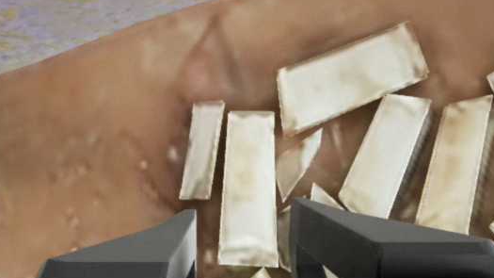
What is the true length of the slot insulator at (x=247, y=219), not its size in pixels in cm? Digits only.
4.1
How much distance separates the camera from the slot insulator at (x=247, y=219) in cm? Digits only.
19.5
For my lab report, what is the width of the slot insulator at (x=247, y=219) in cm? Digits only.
1.4
